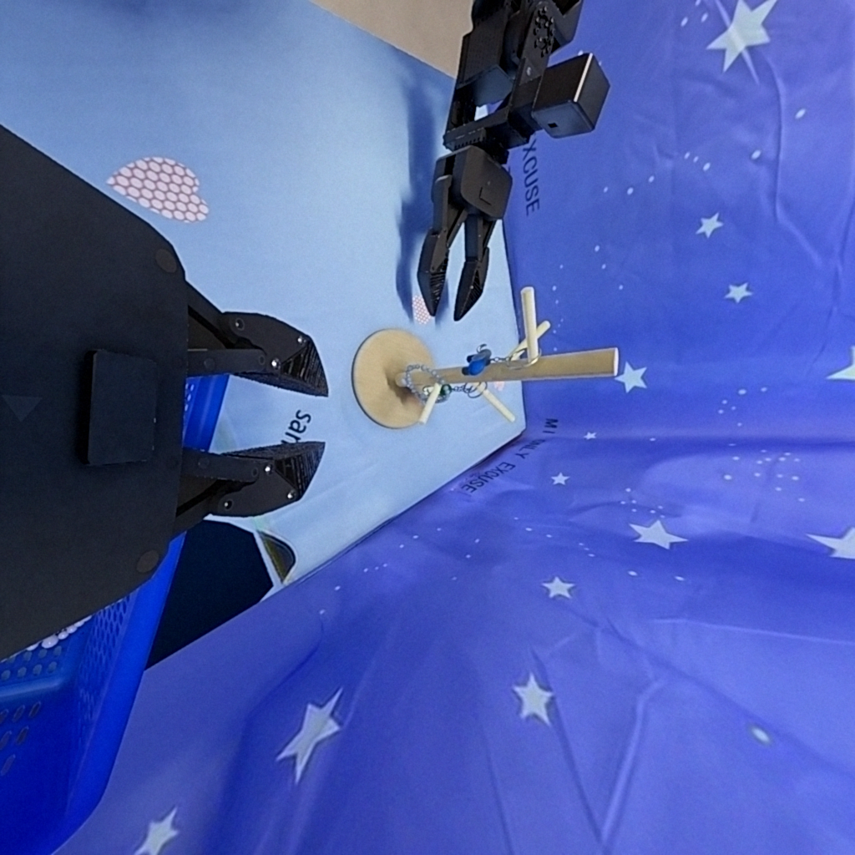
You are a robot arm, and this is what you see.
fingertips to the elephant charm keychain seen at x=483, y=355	15.7 cm
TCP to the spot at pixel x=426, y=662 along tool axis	0.7 cm
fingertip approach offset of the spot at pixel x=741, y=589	2.8 cm
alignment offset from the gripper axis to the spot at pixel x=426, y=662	Right by 7.3 cm, then down by 17.0 cm
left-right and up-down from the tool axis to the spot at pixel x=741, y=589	Right by 29.2 cm, then down by 11.8 cm
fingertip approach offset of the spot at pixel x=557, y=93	5.8 cm
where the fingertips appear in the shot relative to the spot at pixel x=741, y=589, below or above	Above
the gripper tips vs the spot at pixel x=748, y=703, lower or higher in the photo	Higher
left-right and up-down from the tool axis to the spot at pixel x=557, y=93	Right by 17.7 cm, then up by 27.2 cm
